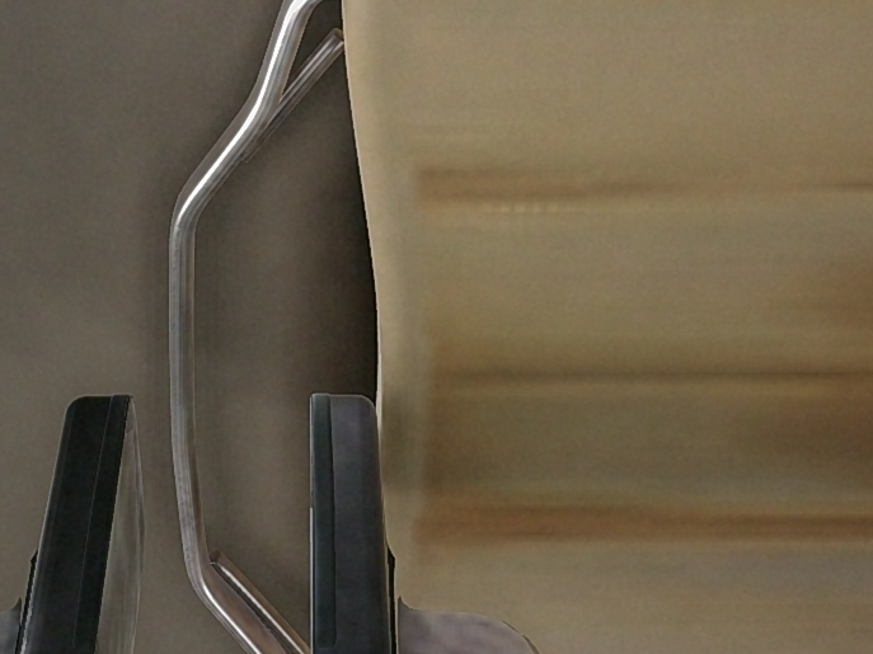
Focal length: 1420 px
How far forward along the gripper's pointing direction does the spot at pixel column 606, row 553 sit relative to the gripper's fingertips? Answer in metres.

0.006 m

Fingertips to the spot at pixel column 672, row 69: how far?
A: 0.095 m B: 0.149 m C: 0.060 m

C

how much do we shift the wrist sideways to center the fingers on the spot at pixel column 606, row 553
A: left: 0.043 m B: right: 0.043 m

B

